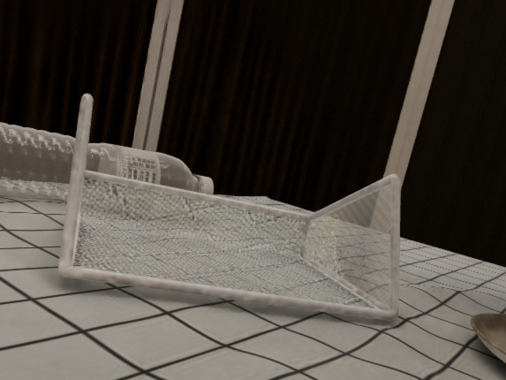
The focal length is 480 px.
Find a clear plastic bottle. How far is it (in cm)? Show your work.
Position in the image: (3, 165)
Edges: (19, 197), (29, 127)
Size in pixels = √((29 - 19)² + (197 - 127)²) = 71 px
Physical size ≈ 6.0 cm
Distance = focal length × physical size / size in pixels = 480 × 6.0 / 71 = 40.6 cm
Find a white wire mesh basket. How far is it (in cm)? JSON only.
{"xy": [245, 250], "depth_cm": 38.9}
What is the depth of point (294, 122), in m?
0.94
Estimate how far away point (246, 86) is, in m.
0.90
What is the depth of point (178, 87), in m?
0.88
